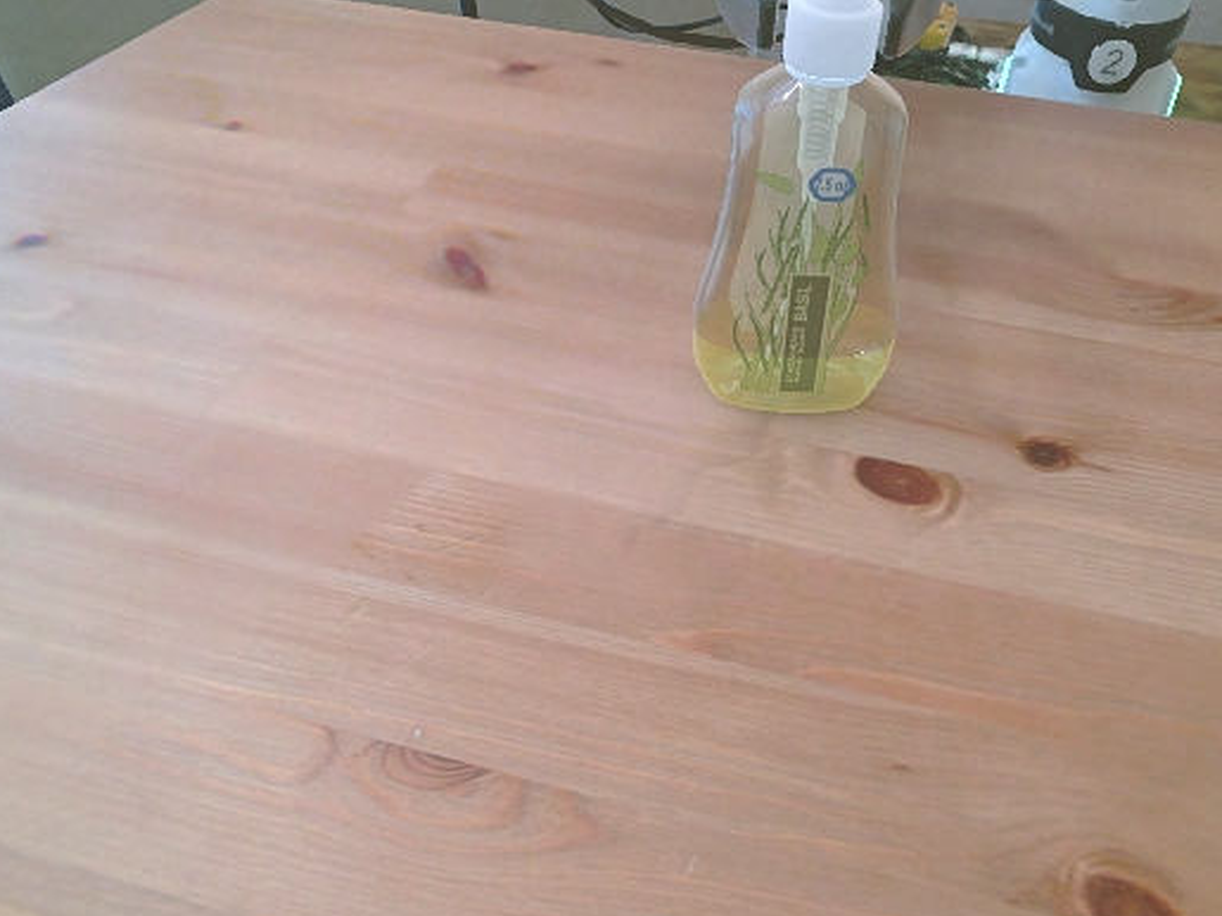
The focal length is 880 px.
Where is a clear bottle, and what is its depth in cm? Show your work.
Location: (800, 323)
Edges: (717, 230), (893, 249)
Size in pixels = sqrt((893 - 717)^2 + (249 - 230)^2) = 177 px
Physical size ≈ 6.0 cm
Depth = focal length * physical size / size in pixels = 880 * 6.0 / 177 = 29.8 cm
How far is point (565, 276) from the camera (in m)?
0.40
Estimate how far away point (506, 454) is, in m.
0.32
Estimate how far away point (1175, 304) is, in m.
0.40
